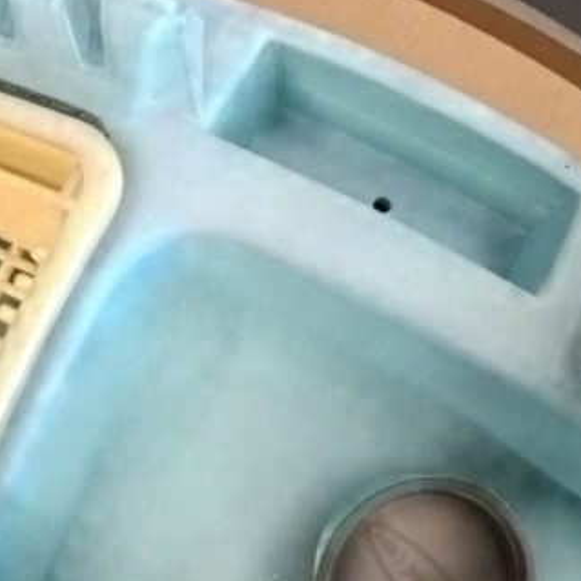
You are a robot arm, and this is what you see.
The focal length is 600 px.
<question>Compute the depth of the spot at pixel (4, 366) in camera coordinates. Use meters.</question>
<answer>Approximately 0.128 m</answer>
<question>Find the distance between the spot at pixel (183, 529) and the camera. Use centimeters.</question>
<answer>Approximately 17.9 cm</answer>
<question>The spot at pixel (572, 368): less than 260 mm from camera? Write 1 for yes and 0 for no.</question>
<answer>1</answer>
